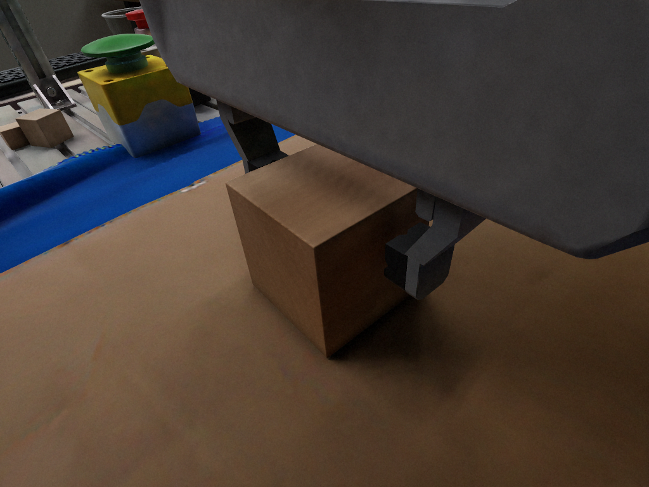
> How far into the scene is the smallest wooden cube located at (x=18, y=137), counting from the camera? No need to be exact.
About 38 centimetres
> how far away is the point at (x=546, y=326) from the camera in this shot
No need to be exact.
About 16 centimetres
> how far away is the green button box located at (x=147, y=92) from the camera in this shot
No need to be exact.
About 33 centimetres
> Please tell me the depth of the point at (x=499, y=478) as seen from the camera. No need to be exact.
About 12 centimetres
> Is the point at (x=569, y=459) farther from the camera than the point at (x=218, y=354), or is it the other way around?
The point at (x=218, y=354)
